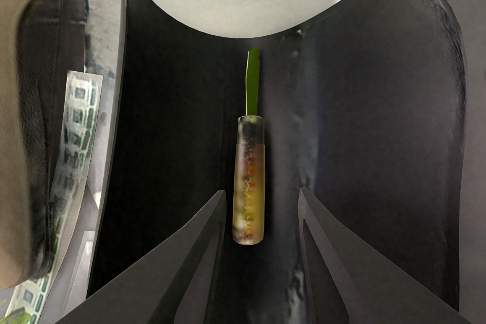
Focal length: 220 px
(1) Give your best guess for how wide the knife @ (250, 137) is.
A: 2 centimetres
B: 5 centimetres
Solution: A
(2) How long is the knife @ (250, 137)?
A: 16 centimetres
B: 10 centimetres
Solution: A
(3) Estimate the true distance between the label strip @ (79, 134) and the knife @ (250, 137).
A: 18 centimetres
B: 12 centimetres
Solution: A
